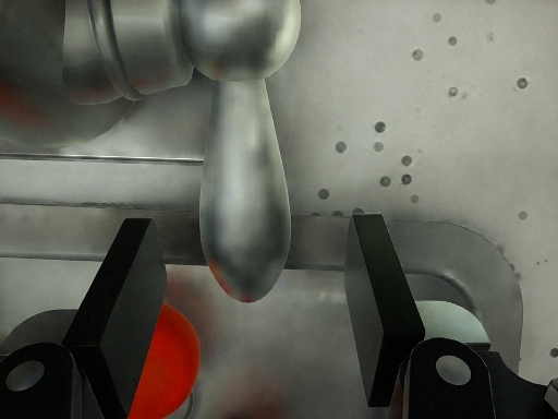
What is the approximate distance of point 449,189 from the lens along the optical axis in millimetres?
127

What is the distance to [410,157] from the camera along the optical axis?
4.97 inches

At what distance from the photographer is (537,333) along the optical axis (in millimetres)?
131

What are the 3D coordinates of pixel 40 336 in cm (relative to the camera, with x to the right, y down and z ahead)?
(-4.1, 2.2, 7.3)

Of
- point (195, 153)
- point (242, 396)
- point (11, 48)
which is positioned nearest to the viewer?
point (11, 48)

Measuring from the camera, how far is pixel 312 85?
0.408 ft

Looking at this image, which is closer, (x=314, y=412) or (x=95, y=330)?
(x=95, y=330)

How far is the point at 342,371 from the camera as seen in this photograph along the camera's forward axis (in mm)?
198

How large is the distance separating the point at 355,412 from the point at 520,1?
176 millimetres

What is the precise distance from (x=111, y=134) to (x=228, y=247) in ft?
0.145

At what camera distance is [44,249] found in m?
0.123

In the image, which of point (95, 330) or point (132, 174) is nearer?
point (95, 330)

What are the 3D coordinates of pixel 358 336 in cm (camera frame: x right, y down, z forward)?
(1.7, 2.7, 9.2)

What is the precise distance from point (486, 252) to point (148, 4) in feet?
0.355

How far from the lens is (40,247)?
123 mm

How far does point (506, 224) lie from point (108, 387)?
11.4 cm

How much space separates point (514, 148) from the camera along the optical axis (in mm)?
126
